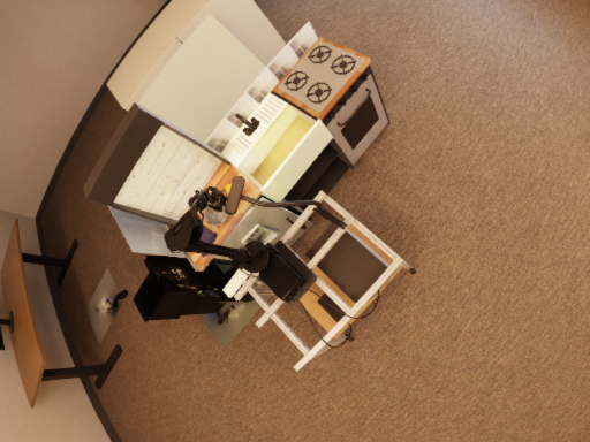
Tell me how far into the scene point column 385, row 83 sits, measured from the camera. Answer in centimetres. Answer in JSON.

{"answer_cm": 152}

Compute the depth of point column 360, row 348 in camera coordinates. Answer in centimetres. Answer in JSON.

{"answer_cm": 132}

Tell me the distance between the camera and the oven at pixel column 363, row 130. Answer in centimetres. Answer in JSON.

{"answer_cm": 134}

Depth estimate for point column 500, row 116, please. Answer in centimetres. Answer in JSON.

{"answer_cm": 122}

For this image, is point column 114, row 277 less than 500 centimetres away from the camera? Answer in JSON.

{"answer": true}

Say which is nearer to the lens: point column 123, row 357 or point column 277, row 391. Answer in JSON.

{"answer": "point column 277, row 391"}

